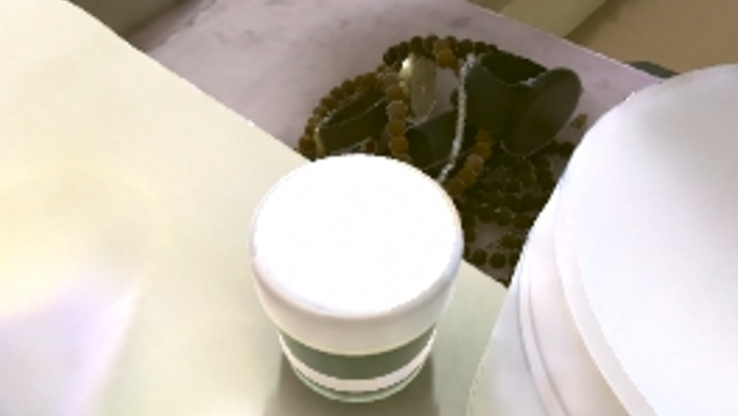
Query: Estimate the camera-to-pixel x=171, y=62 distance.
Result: 32.1 cm
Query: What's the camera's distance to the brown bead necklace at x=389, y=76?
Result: 25.9 cm
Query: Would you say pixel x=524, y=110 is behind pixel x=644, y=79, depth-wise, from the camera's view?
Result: no
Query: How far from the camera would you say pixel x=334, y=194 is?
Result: 8.1 cm
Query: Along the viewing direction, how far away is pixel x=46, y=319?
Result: 10.4 cm
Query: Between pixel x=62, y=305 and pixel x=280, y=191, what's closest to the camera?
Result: pixel x=280, y=191
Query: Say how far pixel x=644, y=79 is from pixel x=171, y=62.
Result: 26.5 cm
